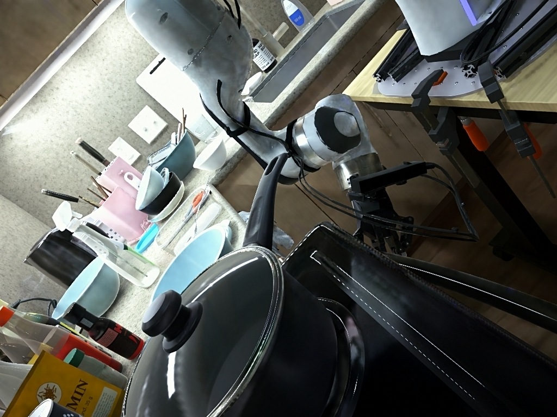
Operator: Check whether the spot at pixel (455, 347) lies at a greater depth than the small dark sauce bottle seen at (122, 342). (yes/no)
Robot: no
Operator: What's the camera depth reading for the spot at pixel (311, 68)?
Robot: about 130.1 centimeters
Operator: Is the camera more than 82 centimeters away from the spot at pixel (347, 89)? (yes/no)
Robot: yes
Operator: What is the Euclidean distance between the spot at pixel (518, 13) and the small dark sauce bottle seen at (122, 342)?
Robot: about 93.1 centimeters
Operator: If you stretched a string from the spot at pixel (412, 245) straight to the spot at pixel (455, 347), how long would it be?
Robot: about 151.5 centimeters
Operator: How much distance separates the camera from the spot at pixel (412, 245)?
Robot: about 173.6 centimeters
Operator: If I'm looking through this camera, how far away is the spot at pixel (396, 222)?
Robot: about 61.7 centimeters
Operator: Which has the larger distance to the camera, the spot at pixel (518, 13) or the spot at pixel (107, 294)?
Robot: the spot at pixel (107, 294)
